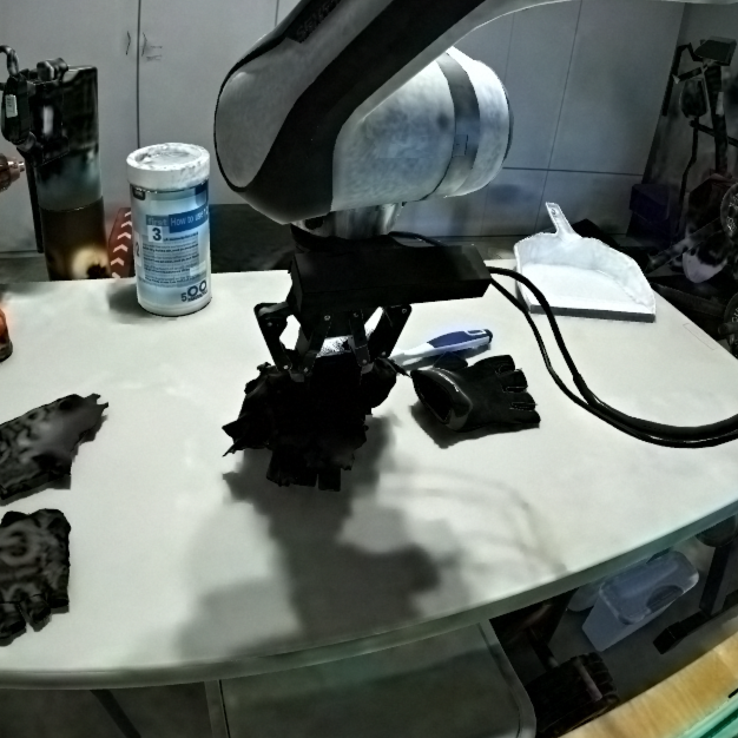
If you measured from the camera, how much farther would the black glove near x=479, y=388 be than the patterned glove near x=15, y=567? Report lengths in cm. Around 25.8 cm deeper.
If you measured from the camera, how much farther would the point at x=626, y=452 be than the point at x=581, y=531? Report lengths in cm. Around 9.3 cm deeper.
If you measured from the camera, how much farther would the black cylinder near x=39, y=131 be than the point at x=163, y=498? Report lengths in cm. Around 11.2 cm deeper.
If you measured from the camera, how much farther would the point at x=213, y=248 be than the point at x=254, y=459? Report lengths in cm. Around 112.0 cm deeper.
